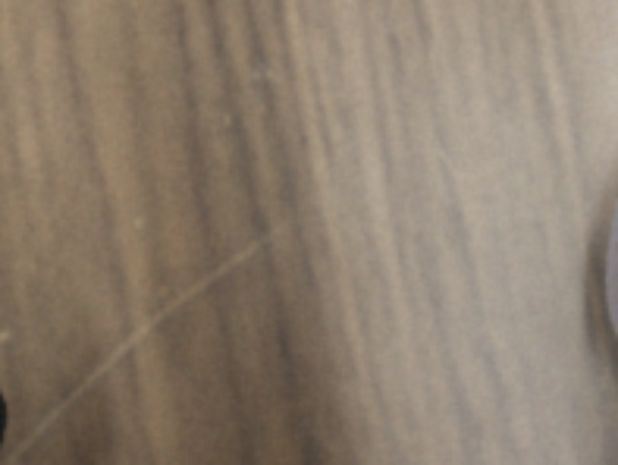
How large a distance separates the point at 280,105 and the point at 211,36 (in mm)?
18

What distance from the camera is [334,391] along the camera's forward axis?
15.4 cm

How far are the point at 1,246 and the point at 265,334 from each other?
0.049 meters

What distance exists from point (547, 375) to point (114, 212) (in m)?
0.081

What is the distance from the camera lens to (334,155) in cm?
15.9

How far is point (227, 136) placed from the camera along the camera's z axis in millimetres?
163

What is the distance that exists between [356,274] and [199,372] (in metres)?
0.032

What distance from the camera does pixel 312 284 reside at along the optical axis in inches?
6.18

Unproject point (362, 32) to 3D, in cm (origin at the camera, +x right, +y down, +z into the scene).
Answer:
(1.0, -3.5, 16.1)

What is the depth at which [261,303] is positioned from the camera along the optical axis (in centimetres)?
15.8

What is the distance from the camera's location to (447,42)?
0.521ft

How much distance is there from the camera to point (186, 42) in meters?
0.166

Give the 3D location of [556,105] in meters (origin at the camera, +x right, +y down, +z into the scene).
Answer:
(0.044, -0.023, 0.154)

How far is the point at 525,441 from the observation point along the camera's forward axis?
14.8 cm

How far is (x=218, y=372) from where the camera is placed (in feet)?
0.517

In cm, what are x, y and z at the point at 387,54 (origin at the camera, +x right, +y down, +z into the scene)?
(1.4, -3.1, 16.0)

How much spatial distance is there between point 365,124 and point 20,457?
0.083 m
